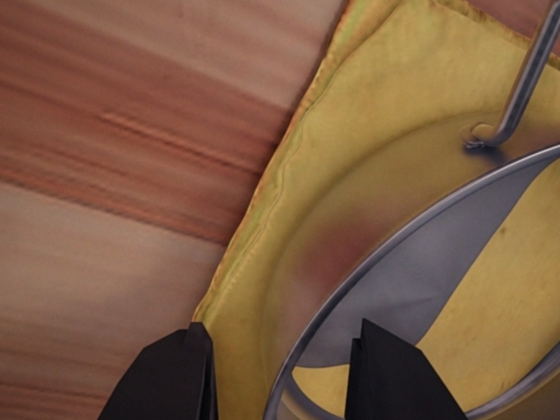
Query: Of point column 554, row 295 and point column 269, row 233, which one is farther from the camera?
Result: point column 554, row 295
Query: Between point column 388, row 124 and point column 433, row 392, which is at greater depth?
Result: point column 388, row 124
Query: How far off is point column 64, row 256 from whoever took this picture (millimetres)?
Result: 99
